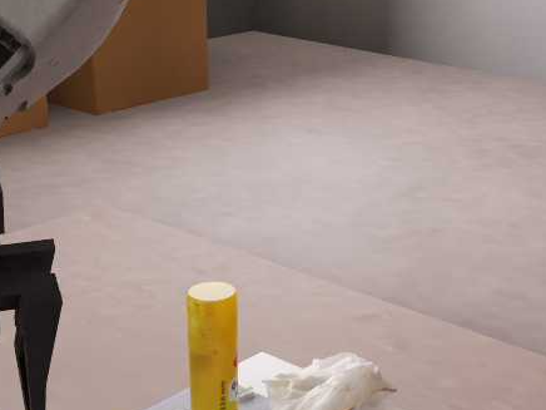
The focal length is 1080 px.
Estimate the camera's range to point 309,232. Give it in m. Round it. Tell me briefly.
Close to 2.4 m.
Estimate the camera's range to point 44,275. Give it in m. Round it. Tell me briefly.
Close to 0.5 m.
Estimate the camera's range to point 392,277. Give it in m. Round it. Tell me briefly.
Close to 2.1 m.
Estimate the camera's range to point 338,391. Give it in m. Round it. Tell me briefly.
Close to 0.7 m.
Estimate the camera's range to point 392,294. Give it in m. Round it. Tell me briefly.
Close to 2.1 m.
Estimate the camera's range to point 24,223. Give it in m. Round it. Tell me briefly.
Close to 2.4 m.
What distance is point 53,48 from the camera at in m? Round it. Tell me briefly.
I'd estimate 0.6 m.
How far is point 392,294 located from point 53,48 in m? Round it. Tell me briefly.
I get 1.5 m.
